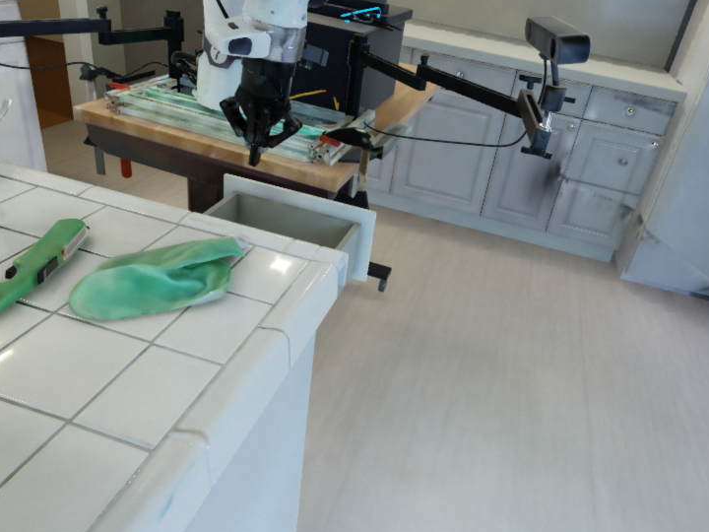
Prompt: How far does the camera sit from the spot at pixel (184, 343) (m)? Digits only.
Response: 0.571

Prompt: Check which of the green cloth at (127, 289) and the spot at pixel (130, 41) is farther from the camera.
Response: spot at pixel (130, 41)

Prompt: what is distance of the spot at pixel (188, 181) to the camera
(in m) Digits only.
Response: 1.224

Prompt: how far is it the spot at pixel (184, 343) to the green cloth at (127, 289)
(in m) Digits only.
Response: 0.096

